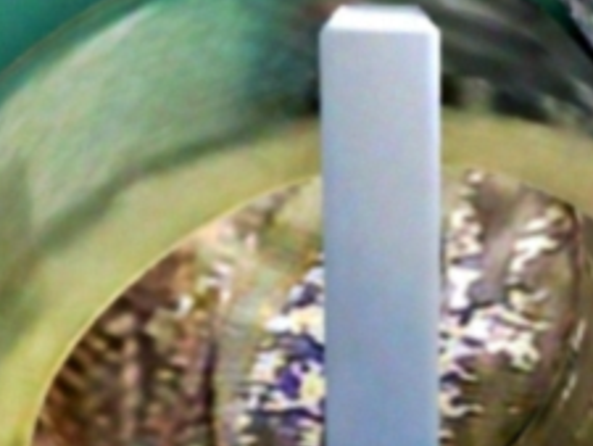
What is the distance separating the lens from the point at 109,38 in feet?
0.618

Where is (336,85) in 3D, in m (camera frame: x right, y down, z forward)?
(0.003, -0.011, 0.144)

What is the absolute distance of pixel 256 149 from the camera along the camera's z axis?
0.541 feet

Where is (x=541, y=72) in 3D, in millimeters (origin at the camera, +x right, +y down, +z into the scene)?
(24, -15, 176)

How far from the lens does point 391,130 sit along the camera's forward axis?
146mm

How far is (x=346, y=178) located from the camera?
14.8 cm

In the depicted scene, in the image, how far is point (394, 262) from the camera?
0.493 feet

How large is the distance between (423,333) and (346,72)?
0.079ft

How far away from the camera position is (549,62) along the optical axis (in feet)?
0.594

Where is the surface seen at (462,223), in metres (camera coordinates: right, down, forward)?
(0.019, 0.000, 0.209)

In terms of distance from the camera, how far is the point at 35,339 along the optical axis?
0.169 meters

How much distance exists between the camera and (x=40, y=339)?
0.169 metres

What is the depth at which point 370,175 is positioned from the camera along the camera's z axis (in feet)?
0.483
